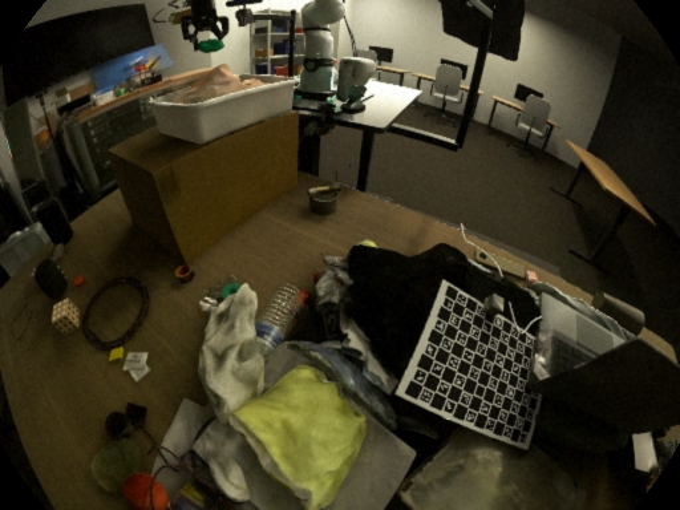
In this picture, how far from the camera is the cardboard box at column 234, row 171?
60.2 cm

Can you tell me which is farther away, the yellow cloth at column 292, row 413 or the laptop at column 599, row 372?
the yellow cloth

How far does the spot at pixel column 408, row 283 lie from the point of view of this shot?
42.2 cm

So how far away from us is the white cloth at column 231, row 371 in this picture?
36.8 cm

For this image, determine the depth of the flat grey rectangle at column 376, row 454.
29.5 cm

From where the camera stands, is the spot at pixel column 148, row 160 or the spot at pixel column 519, row 372 closer?
the spot at pixel column 519, row 372

Which is at less depth: the spot at pixel column 126, row 405 or the spot at pixel column 393, row 504?
the spot at pixel column 393, row 504

